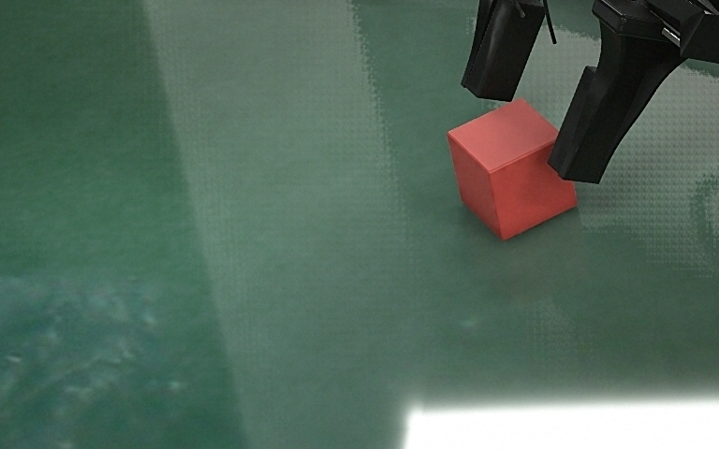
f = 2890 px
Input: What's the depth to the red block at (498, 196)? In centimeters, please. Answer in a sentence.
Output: The estimated depth of the red block at (498, 196) from the camera is 113.7 cm.
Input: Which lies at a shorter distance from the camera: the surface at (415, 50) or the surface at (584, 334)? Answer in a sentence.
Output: Comparing the surface at (415, 50) and the surface at (584, 334), the smaller distance from the camera belongs to the surface at (584, 334).
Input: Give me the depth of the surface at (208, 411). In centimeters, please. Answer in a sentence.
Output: The distance between the lens and the surface at (208, 411) is 110.6 cm.
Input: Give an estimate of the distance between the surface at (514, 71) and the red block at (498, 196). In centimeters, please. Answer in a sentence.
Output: The estimated distance from the red block at (498, 196) to the surface at (514, 71) is 6.1 cm.
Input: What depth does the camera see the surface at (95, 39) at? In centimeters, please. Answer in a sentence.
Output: In this image, the depth of the surface at (95, 39) is roughly 132.7 cm.
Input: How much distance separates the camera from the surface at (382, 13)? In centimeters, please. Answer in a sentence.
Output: In camera coordinates, the surface at (382, 13) has a depth of 129.8 cm.
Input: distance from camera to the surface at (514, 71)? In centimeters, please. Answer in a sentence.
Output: The camera is separated from the surface at (514, 71) by 117.0 cm.
